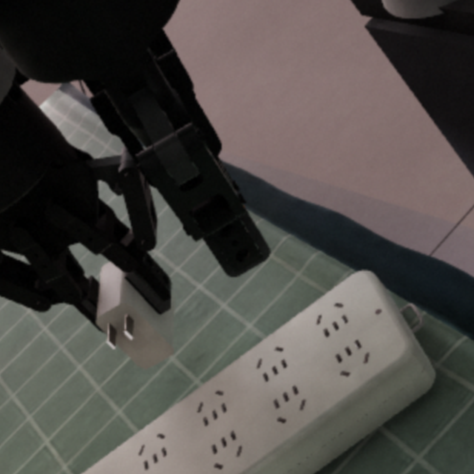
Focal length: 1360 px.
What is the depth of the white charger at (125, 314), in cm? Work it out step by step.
Actual span ≈ 5.2 cm
Endpoints: (98, 300), (173, 340)
Apparent span = √((173 - 98)² + (340 - 300)²) = 85 px
Distance = focal length · actual span / apparent span = 1360 · 5.2 / 85 = 83.2 cm
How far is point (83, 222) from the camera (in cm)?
77.5
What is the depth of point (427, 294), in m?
0.774
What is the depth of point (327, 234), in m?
0.876
